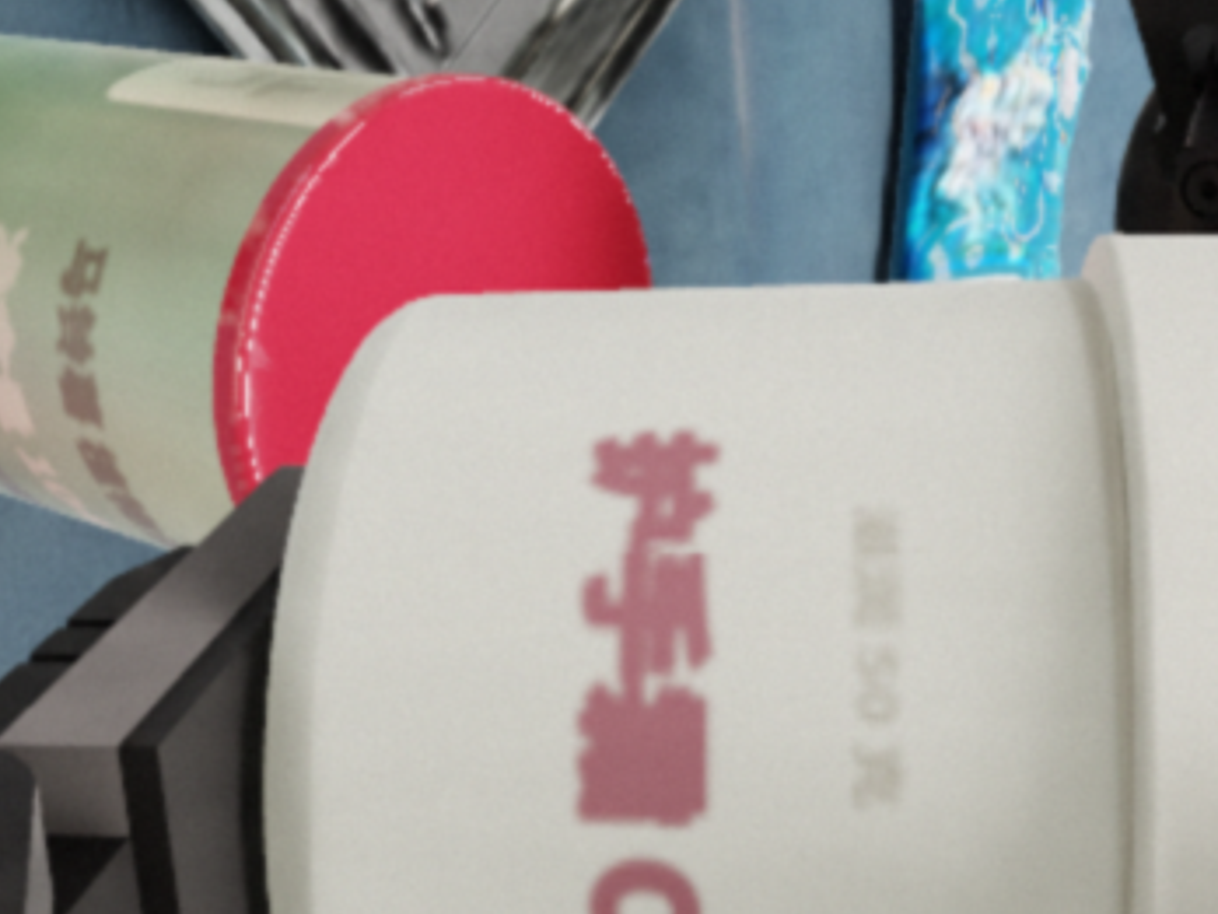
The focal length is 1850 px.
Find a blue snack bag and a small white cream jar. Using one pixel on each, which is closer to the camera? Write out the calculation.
Blue snack bag: pixel (1023, 78), depth: about 64.8 cm
Small white cream jar: pixel (596, 604), depth: about 8.1 cm
Compare the depths: 8.1 < 64.8
Answer: small white cream jar
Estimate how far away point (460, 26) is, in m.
0.473
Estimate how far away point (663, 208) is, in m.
0.555
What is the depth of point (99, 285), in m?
0.212
